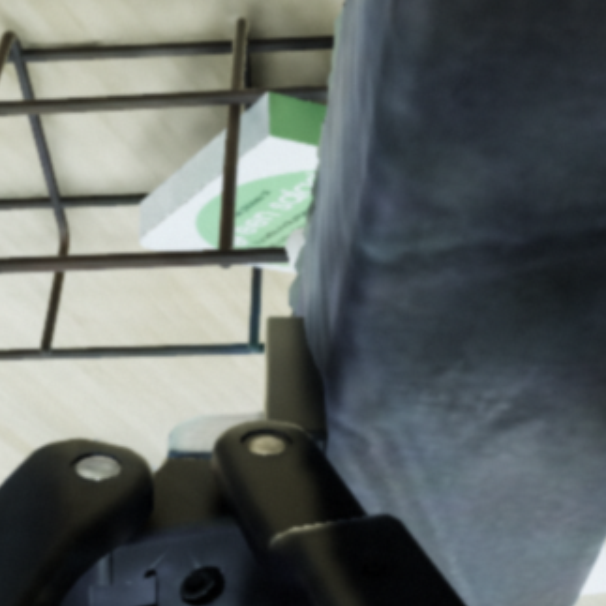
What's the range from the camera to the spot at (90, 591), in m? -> ~0.118 meters
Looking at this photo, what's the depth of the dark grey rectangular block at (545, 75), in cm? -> ~10.7 centimeters
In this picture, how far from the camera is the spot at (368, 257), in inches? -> ~4.9 inches
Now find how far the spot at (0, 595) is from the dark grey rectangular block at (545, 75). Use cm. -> ~6.8 centimeters
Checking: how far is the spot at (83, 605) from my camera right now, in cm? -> ~11.9 centimeters
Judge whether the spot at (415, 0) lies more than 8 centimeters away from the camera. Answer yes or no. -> yes
